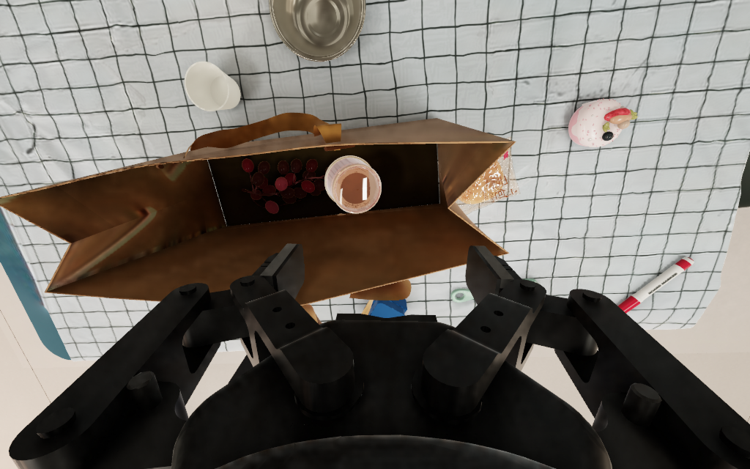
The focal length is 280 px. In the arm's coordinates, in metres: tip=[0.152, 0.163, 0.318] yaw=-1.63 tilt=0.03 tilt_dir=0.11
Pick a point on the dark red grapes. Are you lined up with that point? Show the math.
Dark red grapes: pixel (261, 183)
Spot straight below the gripper: (384, 177)
Offset right in the picture ≈ -0.202 m
Offset up in the picture ≈ -0.007 m
Picture right, in the arm's axes = (cos(yaw), sin(yaw)) = (cos(-1.63), sin(-1.63)) = (-0.059, -0.998)
Picture up, in the arm's axes = (-sin(yaw), cos(yaw)) = (0.998, -0.059)
Move = offset right · picture right + offset up · picture up = -0.202 · (-0.059, -0.998) + (-0.007) · (0.998, -0.059) = (0.005, 0.202) m
Goal = tip + move = (0.152, 0.163) + (0.005, 0.202) = (0.157, 0.365) m
Distance to move = √(0.005² + 0.202²) = 0.202 m
Lined up (within 0.02 m)? 0.202 ≥ 0.02, so no
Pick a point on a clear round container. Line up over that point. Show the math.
Clear round container: pixel (346, 160)
Spot straight below the gripper: (384, 177)
Offset right in the picture ≈ -0.060 m
Offset up in the picture ≈ 0.032 m
Picture right, in the arm's axes = (cos(yaw), sin(yaw)) = (cos(-1.63), sin(-1.63)) = (-0.059, -0.998)
Picture up, in the arm's axes = (-sin(yaw), cos(yaw)) = (0.998, -0.059)
Move = offset right · picture right + offset up · picture up = -0.060 · (-0.059, -0.998) + 0.032 · (0.998, -0.059) = (0.035, 0.058) m
Goal = tip + move = (0.152, 0.163) + (0.035, 0.058) = (0.187, 0.221) m
Distance to move = √(0.035² + 0.058²) = 0.068 m
Lined up before moving (within 0.02 m)? 0.068 ≥ 0.02, so no
